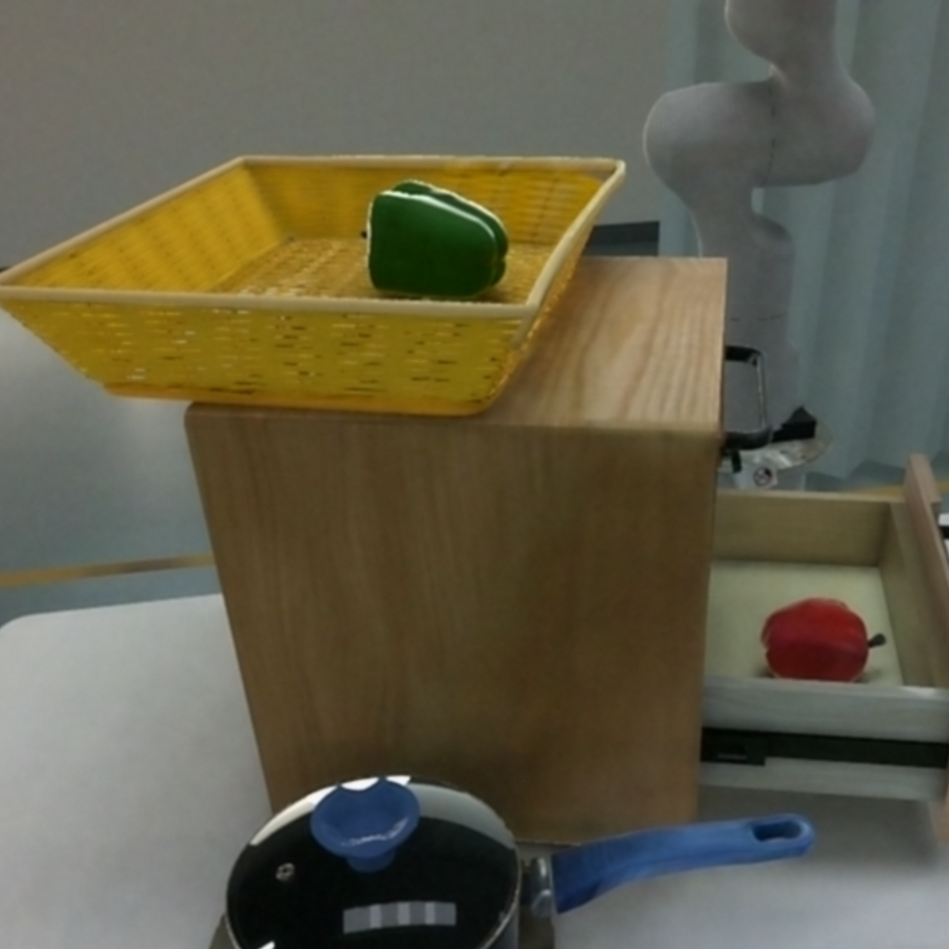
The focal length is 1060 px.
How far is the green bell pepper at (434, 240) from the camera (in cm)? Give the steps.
Physical size: about 7.7 cm
Opposite edges: (428, 297), (440, 189)
Size in pixels = sqrt((440 - 428)^2 + (297 - 189)^2) = 109 px
Depth = focal length * physical size / size in pixels = 1060 * 7.7 / 109 = 74.9 cm
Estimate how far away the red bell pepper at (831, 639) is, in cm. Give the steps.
Physical size: about 9.7 cm
Opposite edges: (760, 636), (885, 643)
Size in pixels = sqrt((885 - 760)^2 + (643 - 636)^2) = 125 px
Depth = focal length * physical size / size in pixels = 1060 * 9.7 / 125 = 82.3 cm
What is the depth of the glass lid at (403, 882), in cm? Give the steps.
Physical size: about 17.1 cm
Opposite edges: (227, 927), (518, 854)
Size in pixels = sqrt((518 - 227)^2 + (927 - 854)^2) = 300 px
Depth = focal length * physical size / size in pixels = 1060 * 17.1 / 300 = 60.4 cm
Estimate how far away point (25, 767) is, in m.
0.859
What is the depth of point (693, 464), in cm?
59.8
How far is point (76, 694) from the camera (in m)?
0.937
